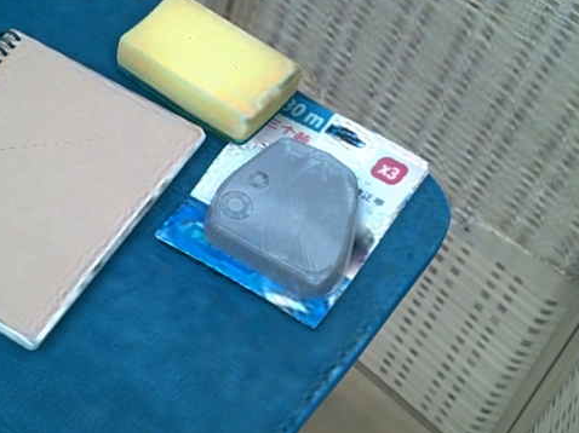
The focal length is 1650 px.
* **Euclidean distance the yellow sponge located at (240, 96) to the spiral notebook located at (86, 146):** 11 cm.
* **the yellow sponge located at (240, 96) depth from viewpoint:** 114 cm.
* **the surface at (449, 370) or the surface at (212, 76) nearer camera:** The surface at (212, 76).
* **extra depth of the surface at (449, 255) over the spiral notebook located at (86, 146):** 59 cm.
